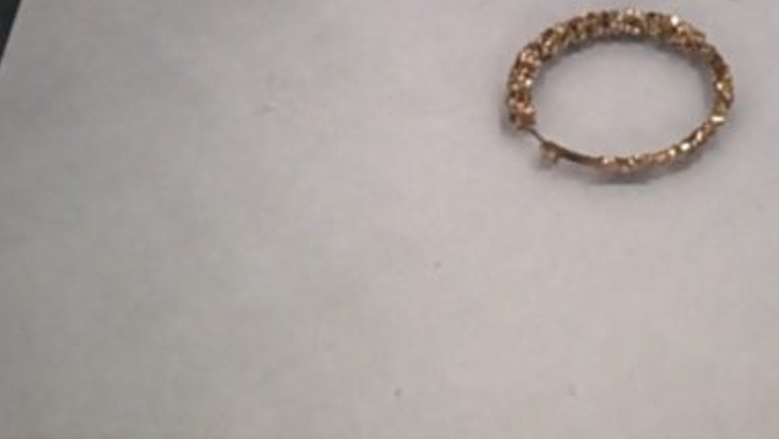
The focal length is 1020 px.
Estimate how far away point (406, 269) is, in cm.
18.5
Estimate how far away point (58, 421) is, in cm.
17.1
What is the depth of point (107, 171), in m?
0.213
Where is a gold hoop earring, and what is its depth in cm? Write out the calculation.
Pixel: (601, 19)
Edges: (506, 90), (733, 90)
Span in pixels = 733 - 506 = 227 px
Real span ~ 4.5 cm
Distance from the camera = focal length * real span / span in pixels = 1020 * 4.5 / 227 = 20.2 cm
